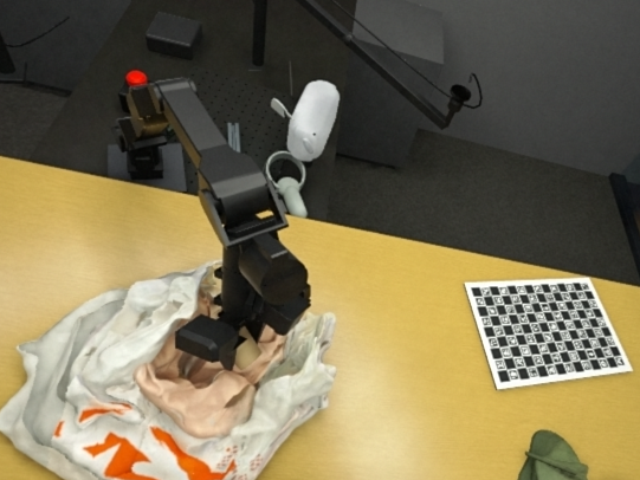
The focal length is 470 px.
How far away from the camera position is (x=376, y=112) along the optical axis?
6.987 ft

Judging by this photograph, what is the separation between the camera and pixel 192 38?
1.325 metres

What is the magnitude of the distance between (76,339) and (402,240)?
0.552 m

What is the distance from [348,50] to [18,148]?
4.899 ft

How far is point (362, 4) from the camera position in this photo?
2.008 m

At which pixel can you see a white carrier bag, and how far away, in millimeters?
(121, 429), 639 millimeters

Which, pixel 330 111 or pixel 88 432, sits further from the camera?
pixel 330 111

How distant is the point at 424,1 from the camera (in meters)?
2.084

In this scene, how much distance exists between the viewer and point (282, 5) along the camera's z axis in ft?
5.101

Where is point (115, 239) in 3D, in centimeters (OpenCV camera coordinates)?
(-32.1, -0.2, 86.3)

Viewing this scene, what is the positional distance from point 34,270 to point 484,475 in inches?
29.78

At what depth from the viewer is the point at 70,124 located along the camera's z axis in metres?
1.182

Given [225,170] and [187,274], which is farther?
[187,274]

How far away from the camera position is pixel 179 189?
1.074 m

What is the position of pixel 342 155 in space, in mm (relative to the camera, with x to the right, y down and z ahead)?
(138, -438, 2441)

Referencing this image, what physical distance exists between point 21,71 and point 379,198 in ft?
4.833

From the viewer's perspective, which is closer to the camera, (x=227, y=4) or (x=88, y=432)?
(x=88, y=432)

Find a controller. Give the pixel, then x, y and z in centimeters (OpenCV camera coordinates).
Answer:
(291,201), at (-5.2, -8.7, 109.4)

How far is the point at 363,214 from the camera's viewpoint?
2.258 meters
